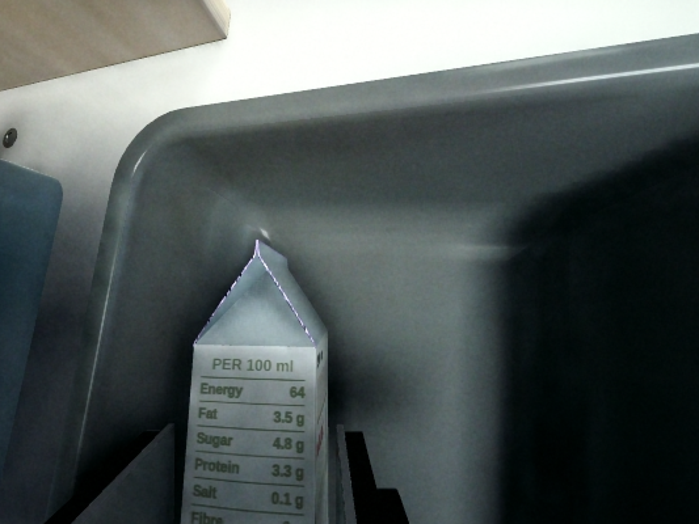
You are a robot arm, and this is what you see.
the point at (192,160)–the white milk box @ (252,405) distance ... 0.075 metres
the point at (290,159) distance from the point at (264,229) ... 0.050 metres
lens-to-white milk box @ (252,405) distance ... 0.068 metres
less depth (the point at (290,159) vs the point at (264,229)) ... the point at (290,159)
the point at (192,160) range from camera ... 0.073 metres
the point at (460,104) depth value ... 0.052 metres
est. distance the point at (189,254) to the point at (449,523) ... 0.128 metres
range to the point at (205,489) ... 0.065 metres
